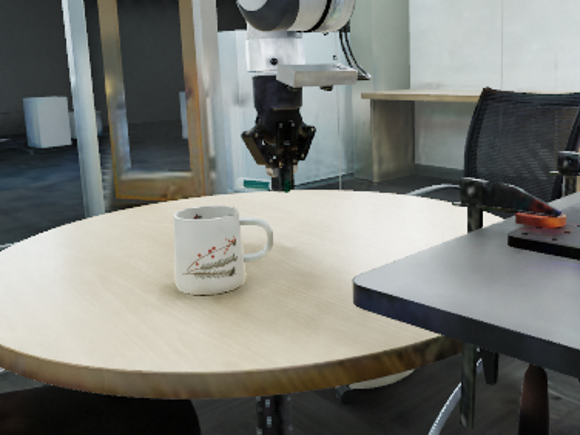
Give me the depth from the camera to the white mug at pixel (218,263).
85.7 cm
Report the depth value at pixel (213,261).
85.5 cm
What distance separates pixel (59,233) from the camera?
124.2 cm
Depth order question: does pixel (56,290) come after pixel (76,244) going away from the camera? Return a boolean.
false
